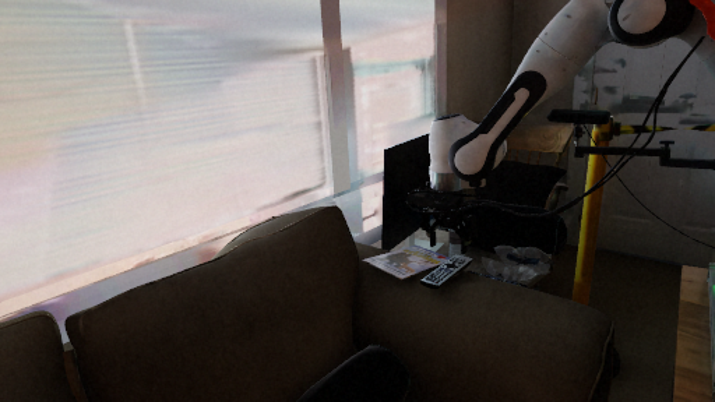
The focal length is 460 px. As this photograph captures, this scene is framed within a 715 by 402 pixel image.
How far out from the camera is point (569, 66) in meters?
0.888

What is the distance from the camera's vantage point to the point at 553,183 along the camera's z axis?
208.2cm

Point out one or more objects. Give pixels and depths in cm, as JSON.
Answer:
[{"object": "clear bag", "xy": [516, 274], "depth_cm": 145.3}, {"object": "silver remote control", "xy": [429, 281], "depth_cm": 114.5}]

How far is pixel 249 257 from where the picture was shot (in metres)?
1.086

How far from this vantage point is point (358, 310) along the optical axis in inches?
49.33

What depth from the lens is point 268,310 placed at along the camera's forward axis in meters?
1.046

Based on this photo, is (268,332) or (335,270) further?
(335,270)

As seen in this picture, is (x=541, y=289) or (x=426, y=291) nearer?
(x=426, y=291)

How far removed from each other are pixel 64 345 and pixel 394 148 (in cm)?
98.5

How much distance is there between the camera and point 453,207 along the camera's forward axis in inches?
40.44

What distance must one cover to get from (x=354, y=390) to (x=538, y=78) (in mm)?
742

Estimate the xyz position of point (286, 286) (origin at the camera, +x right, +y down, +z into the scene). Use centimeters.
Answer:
(-17.1, 20.8, 110.6)

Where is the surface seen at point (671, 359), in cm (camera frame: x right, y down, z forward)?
(132.1, 66.8, 192.6)

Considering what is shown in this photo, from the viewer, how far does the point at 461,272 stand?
125.5 cm

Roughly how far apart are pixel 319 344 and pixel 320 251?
24.0 cm

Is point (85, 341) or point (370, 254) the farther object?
point (370, 254)

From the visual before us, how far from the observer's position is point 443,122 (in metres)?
1.057

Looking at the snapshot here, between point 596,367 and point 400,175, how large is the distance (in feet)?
2.513
